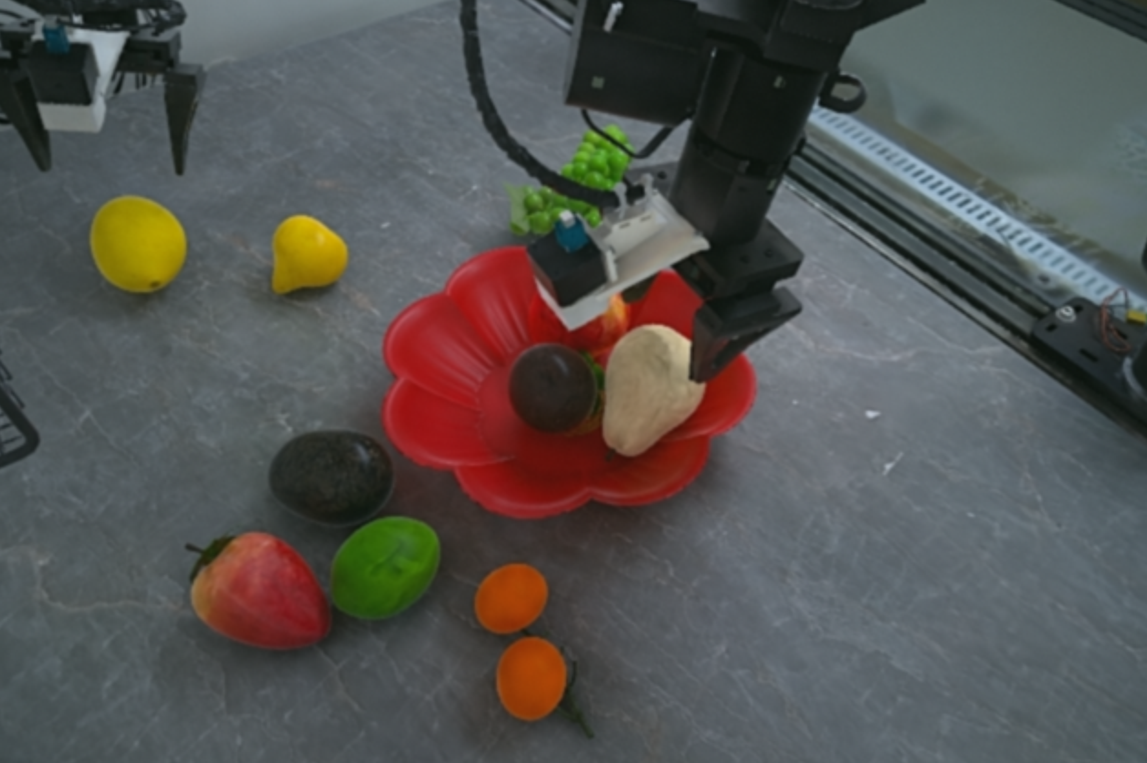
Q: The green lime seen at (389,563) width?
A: approximately 0.059 m
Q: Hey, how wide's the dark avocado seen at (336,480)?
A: approximately 0.078 m
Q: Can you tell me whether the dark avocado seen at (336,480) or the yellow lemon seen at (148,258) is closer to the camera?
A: the dark avocado
